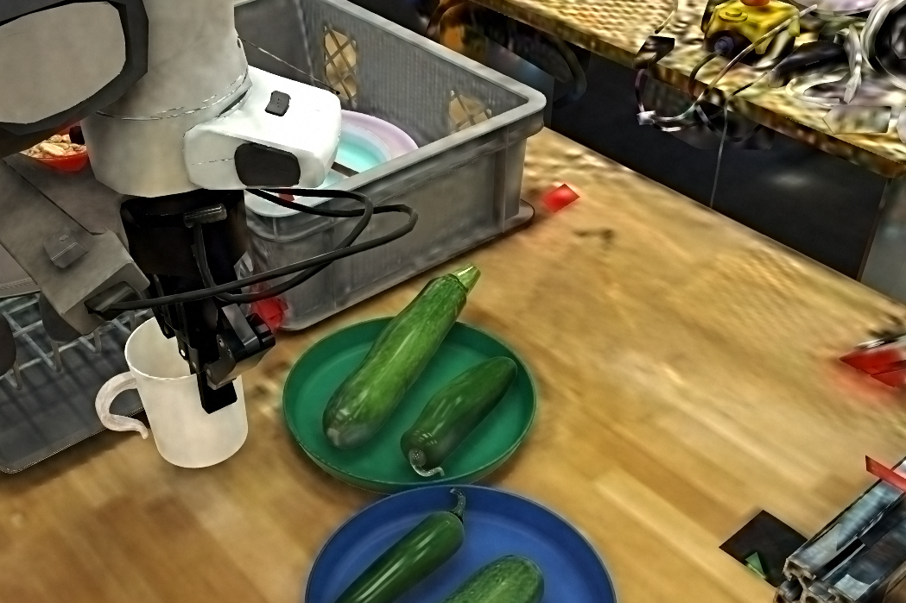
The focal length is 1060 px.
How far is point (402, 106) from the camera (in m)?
1.076
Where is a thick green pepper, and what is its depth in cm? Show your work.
Position in the image: (453, 409)
Opposite edges: (434, 393), (477, 426)
Span in the image = √((477 - 434)² + (426 - 393)²) = 54 px
Physical span ≈ 3.8 cm
Depth = focal length · physical span / span in the image = 1060 · 3.8 / 54 = 74.6 cm
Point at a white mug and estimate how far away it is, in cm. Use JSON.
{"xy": [215, 431], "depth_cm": 69.5}
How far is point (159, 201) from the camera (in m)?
0.534
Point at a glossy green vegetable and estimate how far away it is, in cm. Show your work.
Position in the image: (440, 530)
Opposite edges: (384, 552), (416, 585)
Span in the image = √((416 - 384)² + (585 - 552)²) = 46 px
Physical span ≈ 2.8 cm
Depth = focal length · physical span / span in the image = 1060 · 2.8 / 46 = 64.5 cm
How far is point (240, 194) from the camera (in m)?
0.564
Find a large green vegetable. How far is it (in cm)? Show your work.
Position in the image: (440, 299)
Opposite edges: (378, 335), (423, 370)
Span in the image = √((423 - 378)² + (370 - 335)²) = 57 px
Physical span ≈ 4.2 cm
Depth = focal length · physical span / span in the image = 1060 · 4.2 / 57 = 78.1 cm
